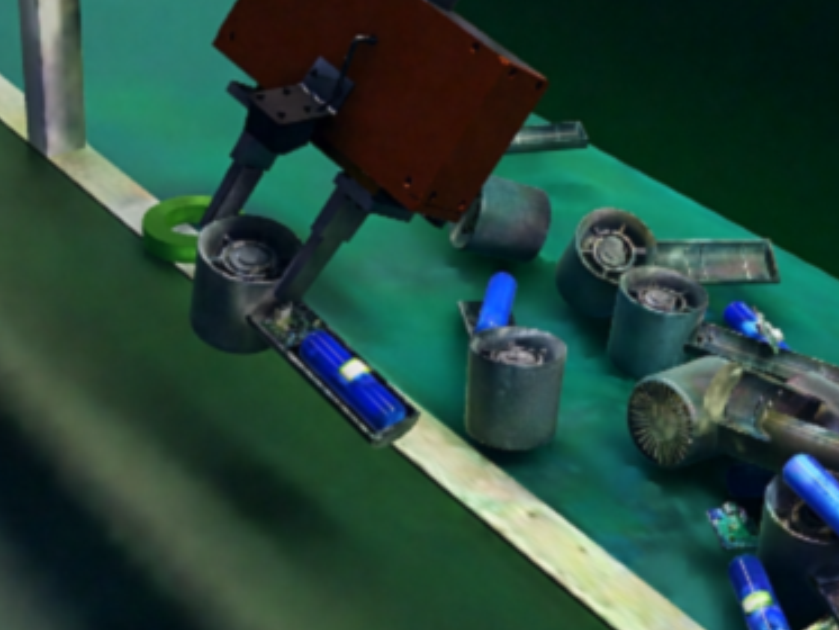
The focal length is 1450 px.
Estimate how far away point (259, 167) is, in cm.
74.6
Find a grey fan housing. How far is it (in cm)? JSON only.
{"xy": [509, 415], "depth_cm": 77.5}
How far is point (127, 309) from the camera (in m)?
0.886
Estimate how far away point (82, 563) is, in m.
0.694
